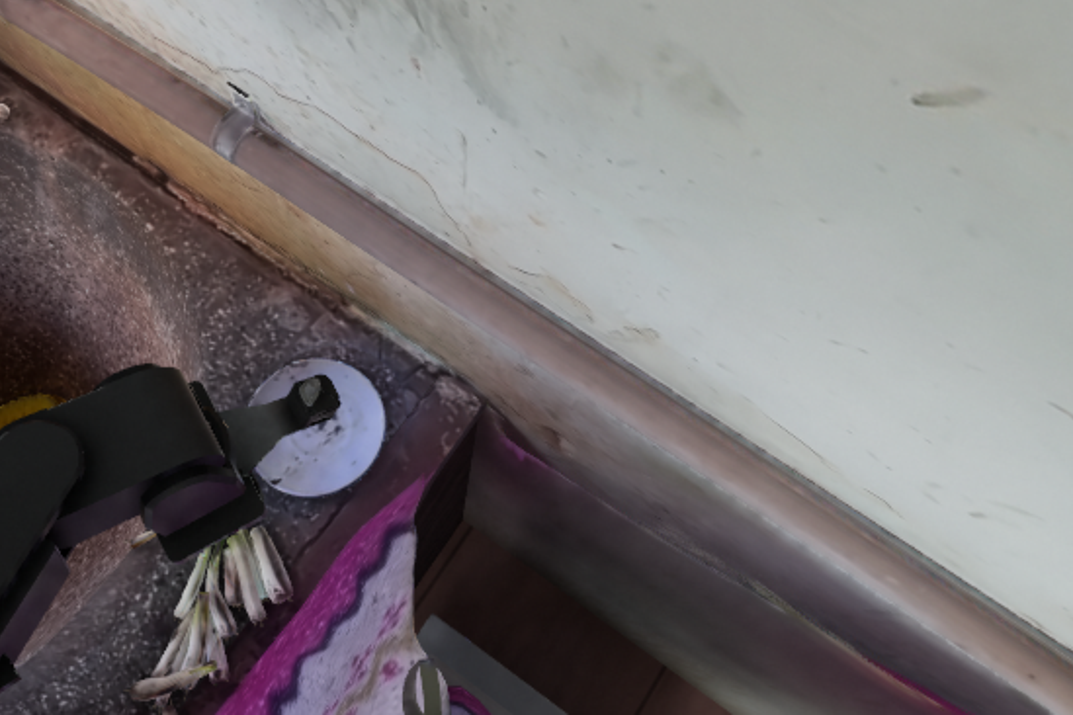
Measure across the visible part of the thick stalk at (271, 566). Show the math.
Actual size: about 5.8 cm
Opposite edges: (258, 525), (283, 601)
Apparent size = sqrt((283 - 258)^2 + (601 - 525)^2) = 80 px
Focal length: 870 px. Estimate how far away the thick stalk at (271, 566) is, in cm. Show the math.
Distance from the camera = focal length * actual size / apparent size = 870 * 5.8 / 80 = 63.1 cm
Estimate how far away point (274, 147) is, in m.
0.480
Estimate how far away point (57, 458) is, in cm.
42.7
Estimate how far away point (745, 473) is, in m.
0.425
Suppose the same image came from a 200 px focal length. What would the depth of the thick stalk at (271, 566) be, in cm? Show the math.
Distance from the camera = focal length * actual size / apparent size = 200 * 5.8 / 80 = 14.5 cm
